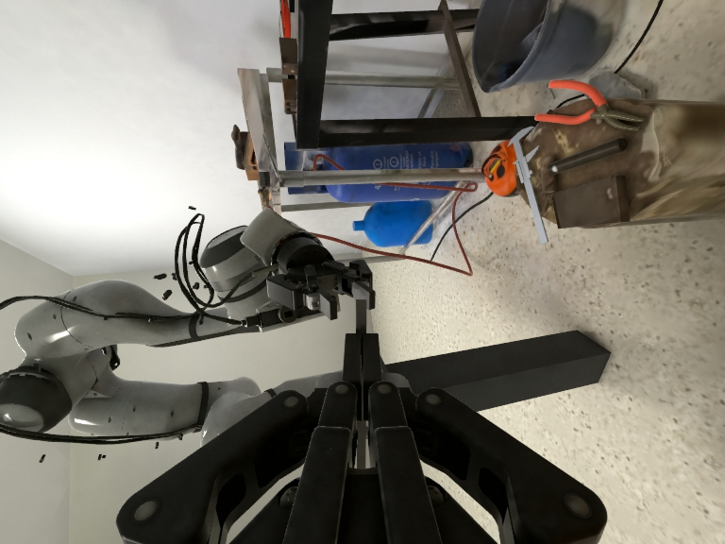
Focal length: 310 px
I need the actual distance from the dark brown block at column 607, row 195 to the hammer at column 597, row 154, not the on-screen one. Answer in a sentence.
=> The distance is about 6.5cm.
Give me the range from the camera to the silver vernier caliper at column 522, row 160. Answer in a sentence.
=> The silver vernier caliper at column 522, row 160 sits about 62.1cm away.
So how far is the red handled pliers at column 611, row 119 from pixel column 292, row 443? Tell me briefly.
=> Best guess: 58.4cm.
